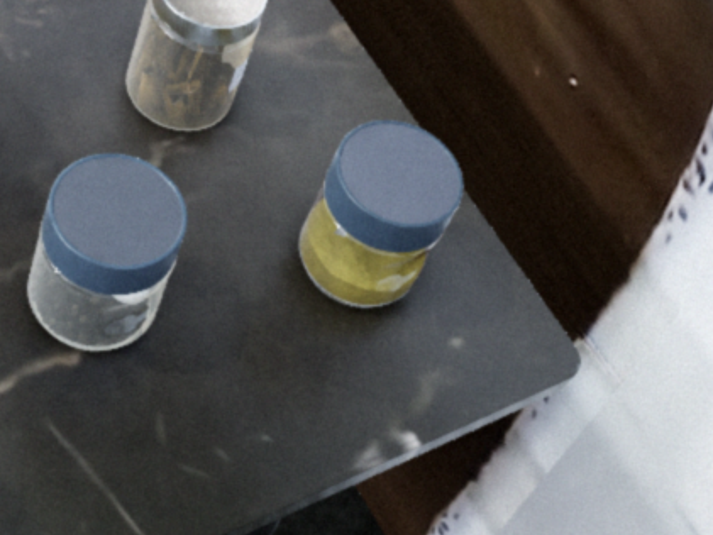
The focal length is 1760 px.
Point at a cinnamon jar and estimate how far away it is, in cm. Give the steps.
Position in the image: (197, 90)
Edges: (133, 50), (238, 82)
Span in the image = sqrt((238 - 133)^2 + (82 - 50)^2) = 110 px
True span: about 7.7 cm
Depth = focal length * true span / span in the image = 1760 * 7.7 / 110 = 123.2 cm
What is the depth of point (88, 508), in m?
1.067
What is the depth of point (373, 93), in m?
1.321
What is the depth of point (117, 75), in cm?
127.8
